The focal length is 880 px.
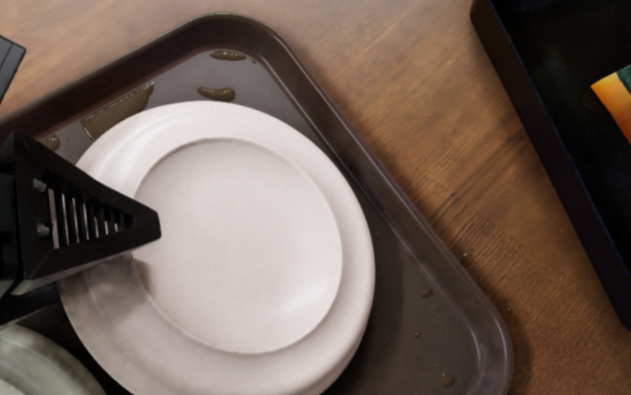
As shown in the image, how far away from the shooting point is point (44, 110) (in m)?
0.508

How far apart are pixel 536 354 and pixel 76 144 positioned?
0.301m

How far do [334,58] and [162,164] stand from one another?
6.36 inches

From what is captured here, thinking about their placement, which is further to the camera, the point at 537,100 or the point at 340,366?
the point at 537,100

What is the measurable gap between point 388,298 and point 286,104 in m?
0.137

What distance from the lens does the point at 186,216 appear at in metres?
0.456

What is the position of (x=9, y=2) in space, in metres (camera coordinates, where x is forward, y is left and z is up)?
(0.542, 0.188, 0.120)

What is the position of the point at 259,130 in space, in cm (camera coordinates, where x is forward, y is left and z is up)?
(49.8, 3.2, 3.8)

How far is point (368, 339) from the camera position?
1.666 feet

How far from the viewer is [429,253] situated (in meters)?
0.524

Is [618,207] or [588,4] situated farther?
[588,4]

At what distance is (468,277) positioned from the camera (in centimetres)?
51.6

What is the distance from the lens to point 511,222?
0.555 m

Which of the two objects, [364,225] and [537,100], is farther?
[537,100]

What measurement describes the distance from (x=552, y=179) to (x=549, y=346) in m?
0.108

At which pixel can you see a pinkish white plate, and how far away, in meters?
[290,324], 0.459 meters

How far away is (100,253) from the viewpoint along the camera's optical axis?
391 mm

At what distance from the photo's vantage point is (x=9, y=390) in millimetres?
442
